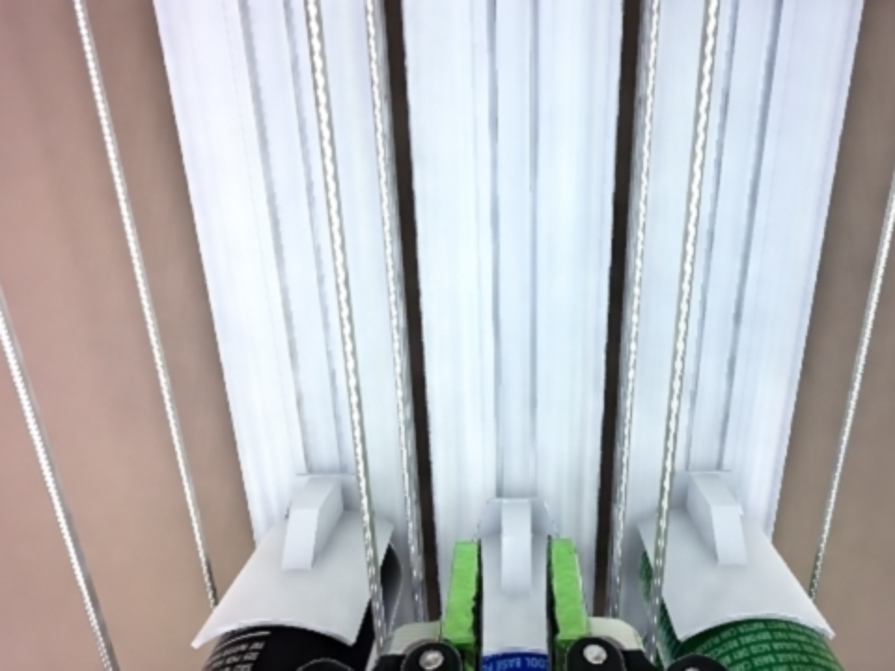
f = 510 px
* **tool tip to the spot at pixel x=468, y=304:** 9.0 cm
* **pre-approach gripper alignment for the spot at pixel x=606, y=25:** Right 2.9 cm / up 16.1 cm
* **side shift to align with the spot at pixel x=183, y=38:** Left 10.0 cm
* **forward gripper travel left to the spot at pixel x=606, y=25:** 3.8 cm
